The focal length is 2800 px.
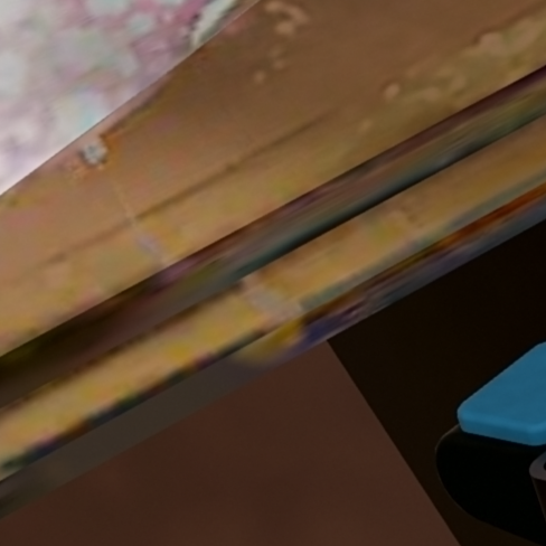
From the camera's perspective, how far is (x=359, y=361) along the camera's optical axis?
121.0cm

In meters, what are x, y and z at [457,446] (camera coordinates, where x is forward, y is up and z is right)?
(0.399, -0.025, 0.026)

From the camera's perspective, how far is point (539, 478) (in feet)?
1.243

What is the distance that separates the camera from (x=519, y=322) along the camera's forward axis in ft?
3.186

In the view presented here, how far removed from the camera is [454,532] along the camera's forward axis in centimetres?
120.5

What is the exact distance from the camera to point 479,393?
0.400 meters

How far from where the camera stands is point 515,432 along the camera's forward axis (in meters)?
0.389

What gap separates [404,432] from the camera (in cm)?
119.9

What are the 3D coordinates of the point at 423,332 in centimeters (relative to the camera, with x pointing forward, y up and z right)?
(109.2, -2.3, 5.9)

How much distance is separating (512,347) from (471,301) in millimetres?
28

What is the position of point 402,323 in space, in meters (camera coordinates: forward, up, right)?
(1.114, -0.020, 0.051)

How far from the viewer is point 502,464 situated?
15.48 inches

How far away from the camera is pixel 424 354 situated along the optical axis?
1.106 metres
